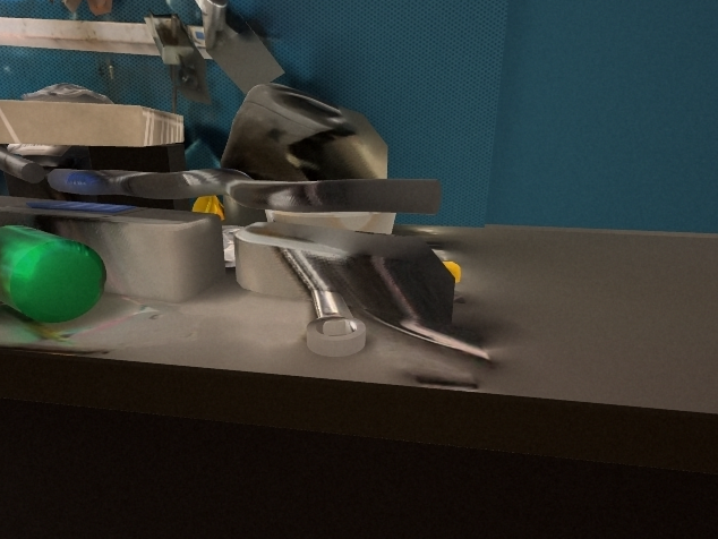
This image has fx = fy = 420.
<question>From the camera, how far is the long silver-grey bar at (344, 194)? (in cm)</question>
<answer>31.2 cm</answer>
<question>What's the range from the camera to the beige striped box at (107, 122)? (in cm)</question>
<answer>42.6 cm</answer>
<question>Farther one, the spot at pixel (325, 224) or the green drink can at (51, 274)?</question>
<answer>the spot at pixel (325, 224)</answer>
<question>What's the distance to the ring spanner at (336, 324) from the camera position? (in cm)</question>
<answer>29.8 cm</answer>
<question>Estimate depth: the spot at pixel (362, 160). (in cm)</question>
<answer>59.8 cm</answer>
